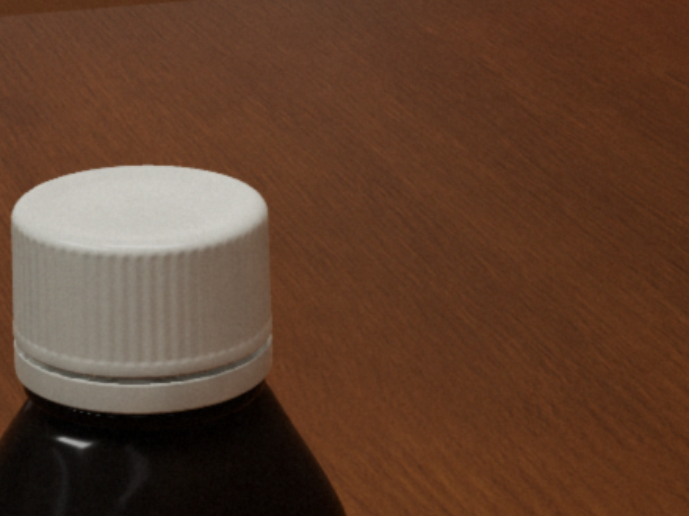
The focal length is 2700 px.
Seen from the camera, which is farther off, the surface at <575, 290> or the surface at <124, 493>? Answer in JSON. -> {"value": "surface at <575, 290>"}
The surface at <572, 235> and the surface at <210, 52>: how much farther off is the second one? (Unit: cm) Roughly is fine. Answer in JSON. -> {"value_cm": 15}
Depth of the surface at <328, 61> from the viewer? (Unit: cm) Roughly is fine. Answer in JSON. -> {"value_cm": 76}
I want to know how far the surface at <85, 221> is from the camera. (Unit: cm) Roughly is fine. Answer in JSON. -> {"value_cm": 30}
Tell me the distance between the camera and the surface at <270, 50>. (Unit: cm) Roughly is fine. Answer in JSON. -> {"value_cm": 77}
